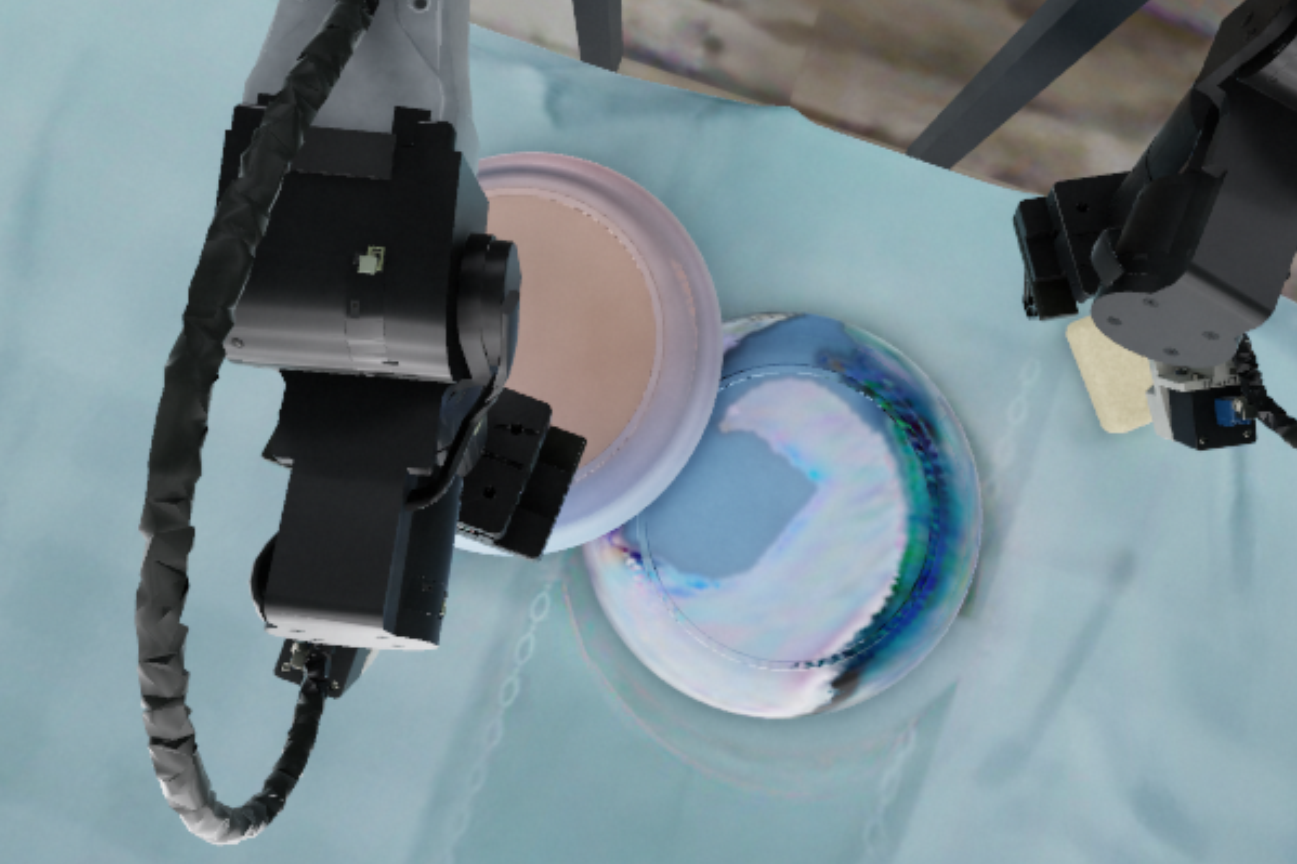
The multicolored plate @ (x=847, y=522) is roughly 19.3 cm across.
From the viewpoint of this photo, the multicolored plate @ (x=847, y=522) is 62.8 cm away.
